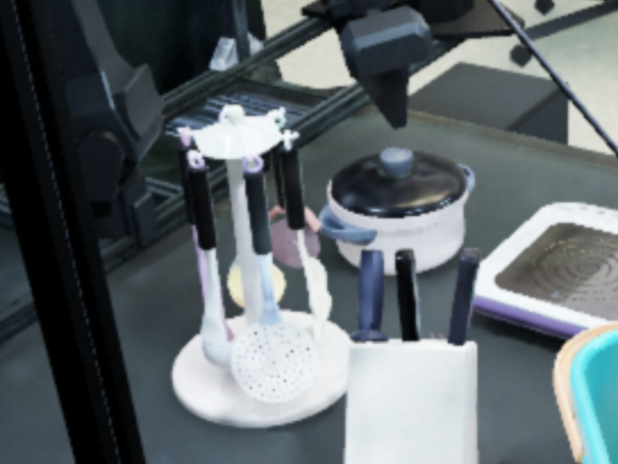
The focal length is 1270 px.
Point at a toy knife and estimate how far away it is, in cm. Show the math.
Pixel: (407, 278)
Edge pixels: (404, 248), (411, 342)
Apparent size = sqrt((411 - 404)**2 + (342 - 248)**2) = 94 px
Actual size ~ 5.5 cm
Depth = focal length * actual size / apparent size = 1270 * 5.5 / 94 = 74.3 cm
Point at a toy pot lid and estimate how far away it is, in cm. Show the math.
Pixel: (389, 185)
Edge pixels: (332, 183), (468, 183)
Apparent size = 468 - 332 = 136 px
Actual size ~ 11.1 cm
Depth = focal length * actual size / apparent size = 1270 * 11.1 / 136 = 103.7 cm
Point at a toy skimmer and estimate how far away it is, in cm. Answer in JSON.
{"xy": [257, 196], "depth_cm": 82.0}
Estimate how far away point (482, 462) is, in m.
0.846
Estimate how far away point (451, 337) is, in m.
0.726
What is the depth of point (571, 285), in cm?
95.0
